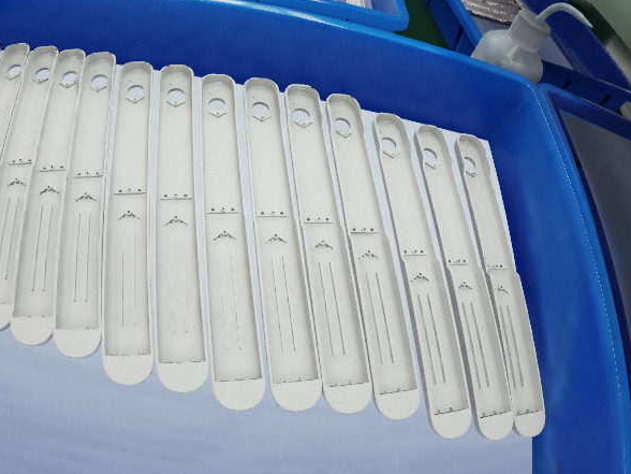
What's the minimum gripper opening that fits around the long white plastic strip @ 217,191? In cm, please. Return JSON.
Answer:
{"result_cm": 2.8}
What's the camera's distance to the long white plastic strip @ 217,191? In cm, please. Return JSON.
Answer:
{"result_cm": 28.4}
